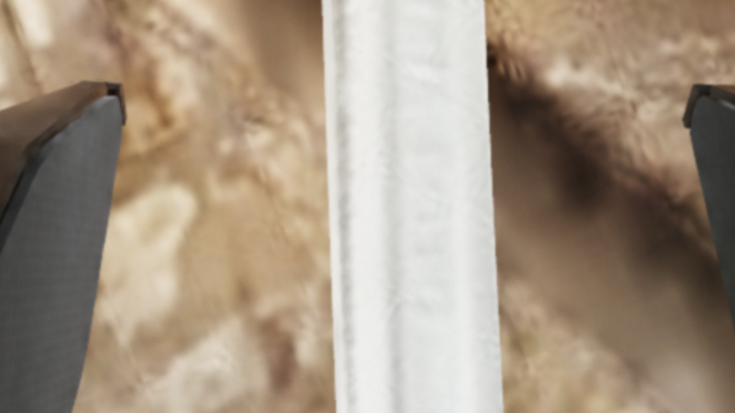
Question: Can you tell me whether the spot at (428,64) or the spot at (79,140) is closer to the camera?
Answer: The spot at (79,140)

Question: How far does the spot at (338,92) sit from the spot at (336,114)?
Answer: 0.3 centimeters

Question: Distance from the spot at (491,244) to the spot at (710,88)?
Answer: 3.3 centimeters

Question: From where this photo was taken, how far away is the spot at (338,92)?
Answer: 12.0 centimeters

